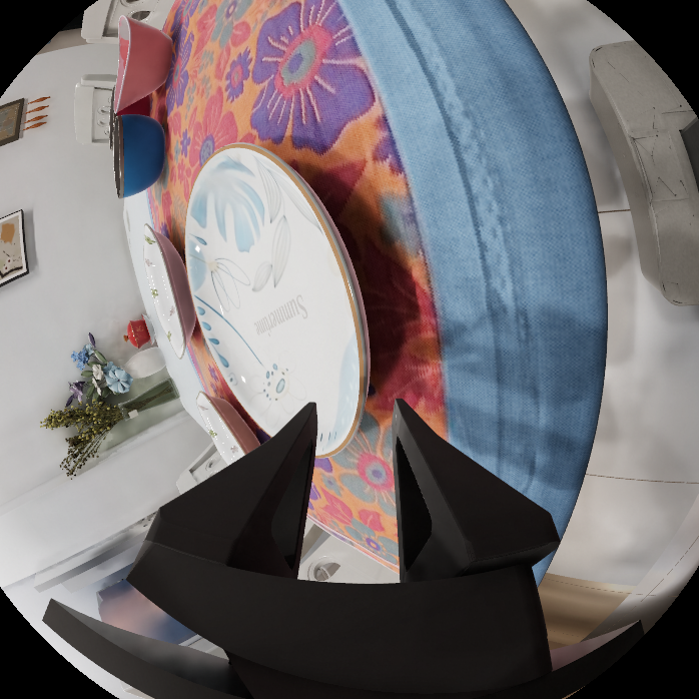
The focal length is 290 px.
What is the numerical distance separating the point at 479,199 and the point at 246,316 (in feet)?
0.628

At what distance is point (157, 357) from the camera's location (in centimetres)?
84.5

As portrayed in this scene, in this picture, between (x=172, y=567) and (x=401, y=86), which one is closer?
(x=172, y=567)

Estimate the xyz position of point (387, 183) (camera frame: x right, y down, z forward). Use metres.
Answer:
(0.016, -0.067, 0.104)

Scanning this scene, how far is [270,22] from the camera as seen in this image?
0.298 ft

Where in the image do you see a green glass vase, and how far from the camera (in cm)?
[149, 398], 81.8 cm

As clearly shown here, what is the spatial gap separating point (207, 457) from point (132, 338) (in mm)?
468

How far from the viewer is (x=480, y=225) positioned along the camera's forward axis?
0.087 m

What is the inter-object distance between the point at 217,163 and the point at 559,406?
0.211 metres

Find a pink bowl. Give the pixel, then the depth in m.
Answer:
(148, 83), 0.183 m

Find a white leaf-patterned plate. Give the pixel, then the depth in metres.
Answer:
[255, 239], 0.174 metres

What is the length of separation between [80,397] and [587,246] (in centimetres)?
118.8

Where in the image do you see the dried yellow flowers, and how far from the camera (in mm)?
(102, 418), 700 mm

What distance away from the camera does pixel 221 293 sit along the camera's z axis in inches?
9.17

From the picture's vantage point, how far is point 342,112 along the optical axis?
0.325ft

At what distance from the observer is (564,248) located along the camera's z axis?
0.071m

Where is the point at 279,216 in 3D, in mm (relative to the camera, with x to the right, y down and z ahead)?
(-39, -74, 147)

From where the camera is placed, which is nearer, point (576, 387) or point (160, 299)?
point (576, 387)

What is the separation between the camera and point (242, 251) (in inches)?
7.52

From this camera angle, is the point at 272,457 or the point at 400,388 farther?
the point at 400,388

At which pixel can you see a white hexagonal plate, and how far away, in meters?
[160, 273], 0.388 meters

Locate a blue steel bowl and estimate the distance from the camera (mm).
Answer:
[137, 134], 211 mm

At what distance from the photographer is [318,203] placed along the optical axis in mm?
93
